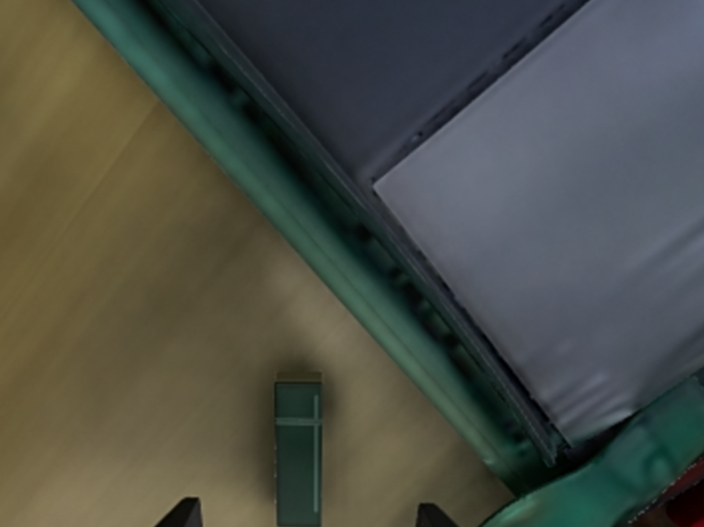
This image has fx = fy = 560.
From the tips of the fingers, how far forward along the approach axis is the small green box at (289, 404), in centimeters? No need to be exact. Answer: 3 centimeters
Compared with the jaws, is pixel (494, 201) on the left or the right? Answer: Right
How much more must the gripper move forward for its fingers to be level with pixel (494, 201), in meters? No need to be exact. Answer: 0.02 meters
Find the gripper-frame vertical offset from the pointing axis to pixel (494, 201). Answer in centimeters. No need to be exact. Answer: 6 centimeters up
